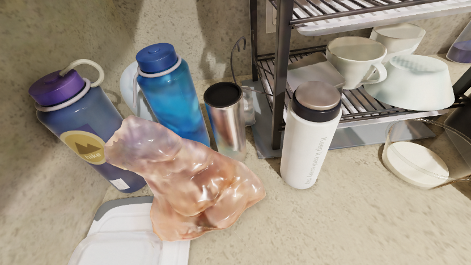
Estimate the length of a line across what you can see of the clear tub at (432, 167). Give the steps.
Actual size ≈ 12.8 cm
Edges: (429, 189), (440, 123)
Size in the image = √((440 − 429)² + (189 − 123)²) = 67 px
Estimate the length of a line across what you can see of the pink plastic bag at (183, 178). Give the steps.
Actual size ≈ 25.7 cm
Edges: (129, 115), (226, 228)
Size in the image = √((226 − 129)² + (228 − 115)²) = 149 px
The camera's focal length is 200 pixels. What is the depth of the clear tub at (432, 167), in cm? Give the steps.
Depth = focal length × actual size / size in the image = 200 × 12.8 / 67 = 38.2 cm
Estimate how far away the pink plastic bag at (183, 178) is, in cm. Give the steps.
Depth = focal length × actual size / size in the image = 200 × 25.7 / 149 = 34.5 cm
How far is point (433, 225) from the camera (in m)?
0.327
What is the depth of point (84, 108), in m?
0.288
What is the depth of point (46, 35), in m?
0.345
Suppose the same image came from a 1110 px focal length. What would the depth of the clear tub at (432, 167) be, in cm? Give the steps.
Depth = focal length × actual size / size in the image = 1110 × 12.8 / 67 = 212.1 cm
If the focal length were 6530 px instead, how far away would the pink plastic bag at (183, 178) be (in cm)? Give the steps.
Depth = focal length × actual size / size in the image = 6530 × 25.7 / 149 = 1126.3 cm
